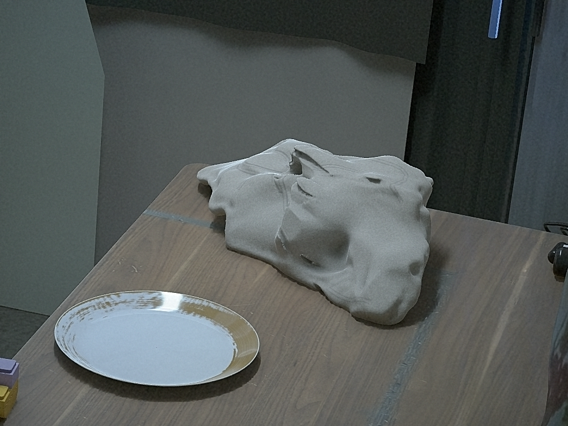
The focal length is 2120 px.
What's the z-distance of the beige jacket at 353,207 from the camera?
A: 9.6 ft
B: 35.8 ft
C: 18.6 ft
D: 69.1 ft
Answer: A
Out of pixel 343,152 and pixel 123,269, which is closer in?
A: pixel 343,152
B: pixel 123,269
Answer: B
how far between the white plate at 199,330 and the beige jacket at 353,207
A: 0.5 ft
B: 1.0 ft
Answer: B
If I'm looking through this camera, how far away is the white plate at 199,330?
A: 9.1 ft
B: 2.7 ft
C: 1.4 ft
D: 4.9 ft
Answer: A
